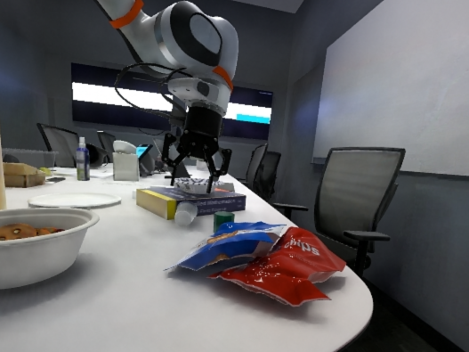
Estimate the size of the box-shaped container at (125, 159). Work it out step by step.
Physical size ≈ 18.3 cm
Opposite edges: (126, 141), (126, 180)
Apparent size = 180 - 141 = 39 px
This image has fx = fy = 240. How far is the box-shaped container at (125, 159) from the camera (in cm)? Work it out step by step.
Distance from the camera = focal length * physical size / apparent size = 240 * 18.3 / 39 = 112.6 cm
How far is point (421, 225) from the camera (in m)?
1.396
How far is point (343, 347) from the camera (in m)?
0.200
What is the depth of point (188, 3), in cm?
40.0
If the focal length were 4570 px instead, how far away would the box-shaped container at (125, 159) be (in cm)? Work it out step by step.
Distance from the camera = focal length * physical size / apparent size = 4570 * 18.3 / 39 = 2144.4 cm
